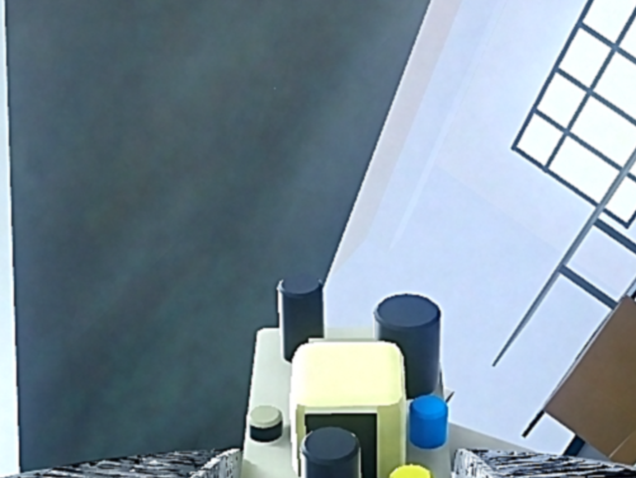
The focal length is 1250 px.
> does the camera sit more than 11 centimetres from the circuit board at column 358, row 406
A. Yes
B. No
A.
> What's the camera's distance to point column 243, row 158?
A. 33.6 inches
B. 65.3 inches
A.
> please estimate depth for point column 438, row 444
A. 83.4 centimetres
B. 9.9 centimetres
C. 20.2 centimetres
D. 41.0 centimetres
C.
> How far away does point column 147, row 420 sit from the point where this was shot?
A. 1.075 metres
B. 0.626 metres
A.
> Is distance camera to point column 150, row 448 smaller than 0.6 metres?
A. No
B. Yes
A.
